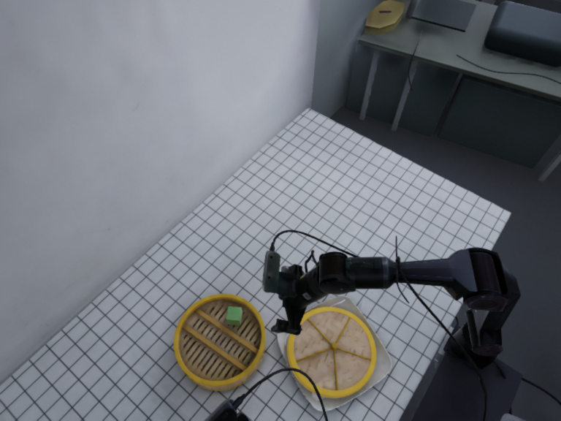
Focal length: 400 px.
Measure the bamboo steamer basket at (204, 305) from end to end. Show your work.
Real span ≈ 22.8 cm
Edge pixels: (219, 293), (219, 391)
Apparent span = 391 - 293 = 98 px
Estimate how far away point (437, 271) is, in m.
0.69
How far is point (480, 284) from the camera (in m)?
0.67
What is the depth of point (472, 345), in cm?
89.9
